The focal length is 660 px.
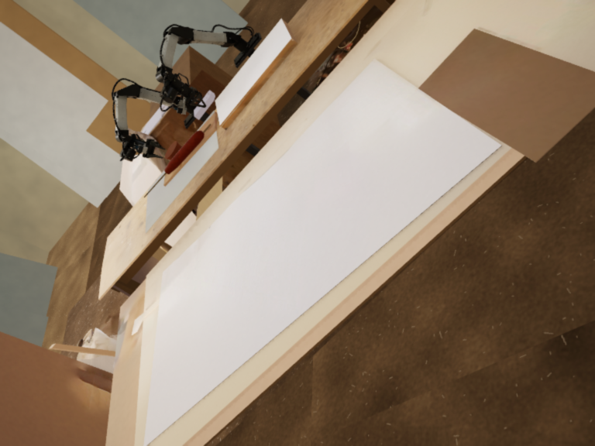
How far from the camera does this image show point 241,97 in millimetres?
3148

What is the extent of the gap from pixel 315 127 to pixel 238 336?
0.92 m

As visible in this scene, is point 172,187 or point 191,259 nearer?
point 191,259

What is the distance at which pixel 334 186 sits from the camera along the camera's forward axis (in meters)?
2.35

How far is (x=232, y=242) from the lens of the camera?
2.75 m

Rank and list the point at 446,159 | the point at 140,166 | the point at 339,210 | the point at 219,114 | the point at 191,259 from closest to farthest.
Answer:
the point at 446,159 → the point at 339,210 → the point at 191,259 → the point at 219,114 → the point at 140,166

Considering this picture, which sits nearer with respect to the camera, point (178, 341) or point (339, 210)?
point (339, 210)

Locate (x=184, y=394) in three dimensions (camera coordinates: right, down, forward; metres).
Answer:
(-0.421, 0.641, 2.453)

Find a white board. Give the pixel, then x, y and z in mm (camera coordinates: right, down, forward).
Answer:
[228,101], at (-346, -608, 3274)

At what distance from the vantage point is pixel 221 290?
103.78 inches

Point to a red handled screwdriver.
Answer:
(179, 159)

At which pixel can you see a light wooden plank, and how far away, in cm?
(167, 177), 349.9 cm

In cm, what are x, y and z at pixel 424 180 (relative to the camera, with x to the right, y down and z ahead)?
(38.1, -12.6, 196.1)

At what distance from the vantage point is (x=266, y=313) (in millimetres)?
2290

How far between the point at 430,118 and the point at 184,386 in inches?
52.56

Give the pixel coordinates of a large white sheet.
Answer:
(317, 185)

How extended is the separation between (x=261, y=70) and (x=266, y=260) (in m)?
1.08

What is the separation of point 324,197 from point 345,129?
0.987 ft

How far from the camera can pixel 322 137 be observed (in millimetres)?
2610

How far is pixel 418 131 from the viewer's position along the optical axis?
2114mm

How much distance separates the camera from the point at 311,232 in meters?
2.32
